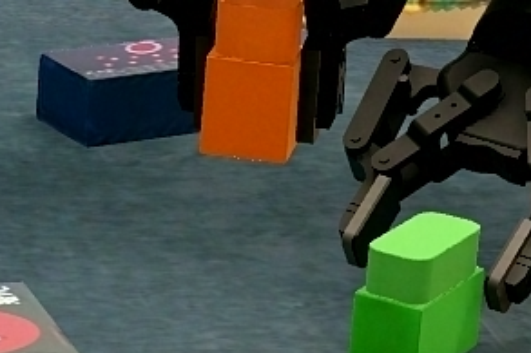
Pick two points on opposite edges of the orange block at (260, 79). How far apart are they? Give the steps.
Physical size ≈ 3.3 cm
Endpoints: (205, 76), (298, 82)
Apparent size = √((298 - 205)² + (82 - 76)²) = 93 px
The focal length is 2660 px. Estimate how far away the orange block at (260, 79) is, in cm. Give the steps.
Depth = focal length · physical size / apparent size = 2660 · 3.3 / 93 = 94.4 cm
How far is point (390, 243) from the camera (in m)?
1.096
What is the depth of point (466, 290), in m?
1.124
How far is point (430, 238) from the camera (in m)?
1.106
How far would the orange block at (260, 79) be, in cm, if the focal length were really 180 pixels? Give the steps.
Depth = focal length · physical size / apparent size = 180 · 3.3 / 93 = 6.4 cm
